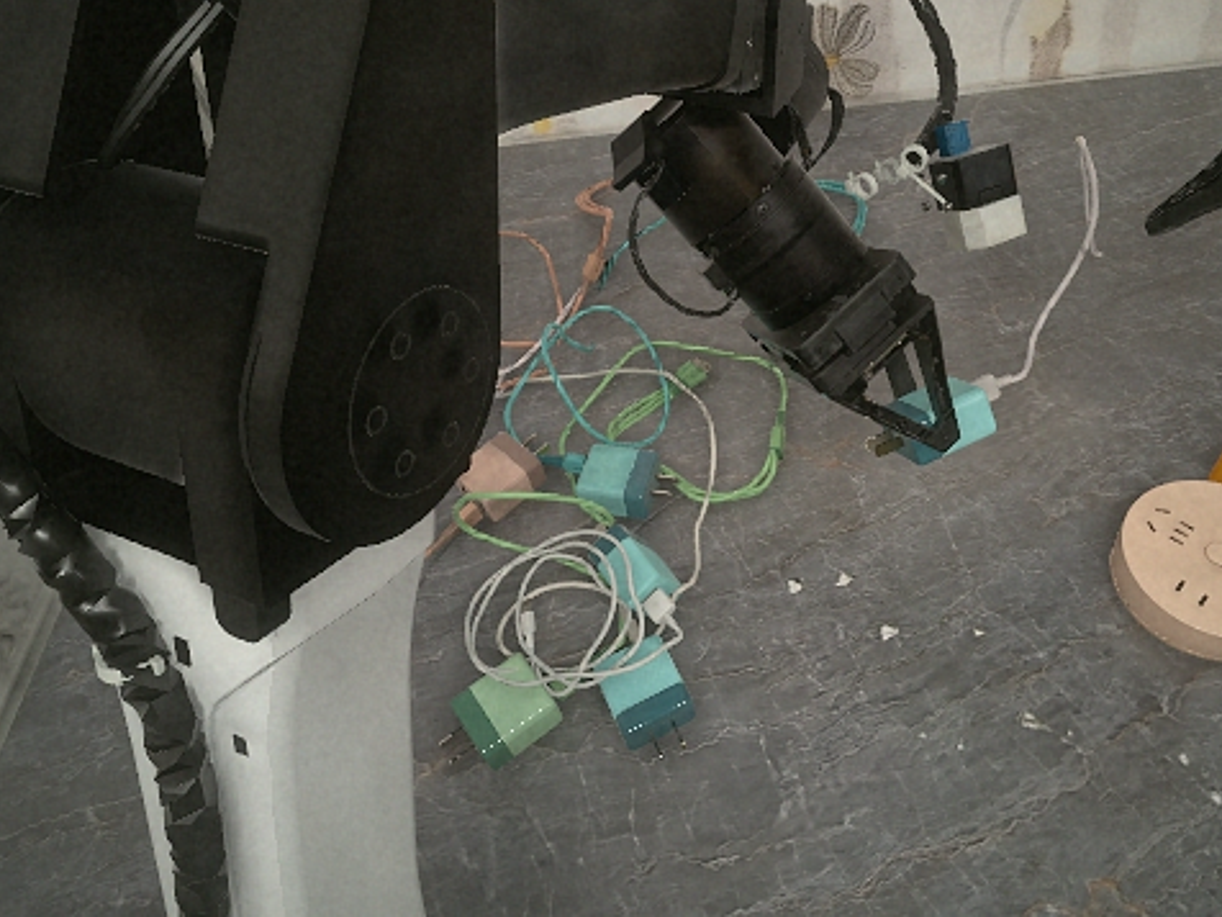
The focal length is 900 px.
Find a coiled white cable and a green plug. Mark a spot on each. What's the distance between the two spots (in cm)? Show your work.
Coiled white cable: pixel (527, 622), depth ≈ 49.9 cm
Green plug: pixel (501, 738), depth ≈ 46.6 cm
Gap in the image plane ≈ 5.2 cm
Depth gap = 49.9 − 46.6 = 3.3 cm
Total distance = √(gap in the image plane² + depth gap²) = √(5.2² + 3.3²) = 6.2 cm
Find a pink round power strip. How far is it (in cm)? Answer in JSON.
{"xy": [1164, 553], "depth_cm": 49.8}
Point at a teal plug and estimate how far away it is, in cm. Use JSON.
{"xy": [974, 417], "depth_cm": 44.9}
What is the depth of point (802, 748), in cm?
47.6
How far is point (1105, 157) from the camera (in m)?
0.775
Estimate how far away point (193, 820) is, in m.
0.188
